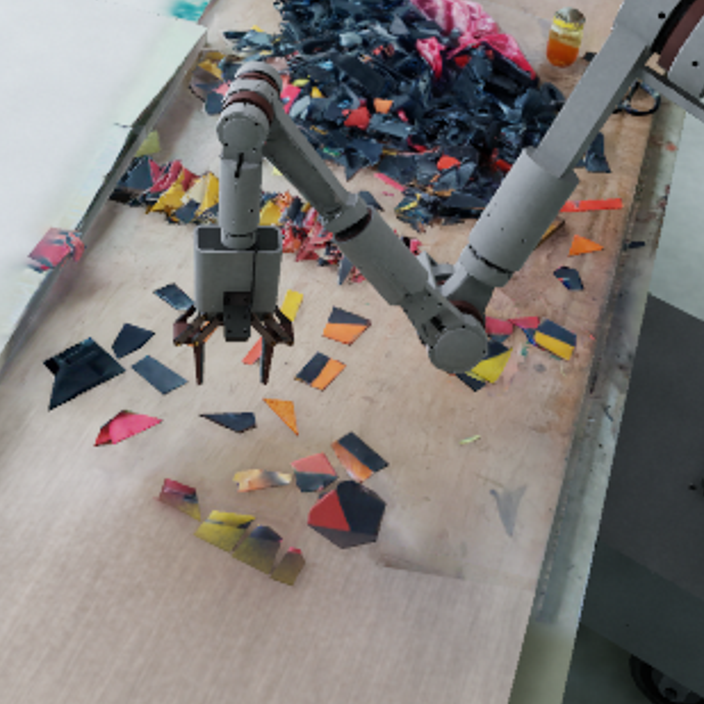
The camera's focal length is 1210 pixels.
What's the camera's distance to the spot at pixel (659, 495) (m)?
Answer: 1.82 m
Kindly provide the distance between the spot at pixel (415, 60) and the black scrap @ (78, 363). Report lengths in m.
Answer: 0.77 m
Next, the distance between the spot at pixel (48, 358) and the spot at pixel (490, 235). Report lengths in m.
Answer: 0.53 m
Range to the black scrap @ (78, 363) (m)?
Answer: 1.40 m
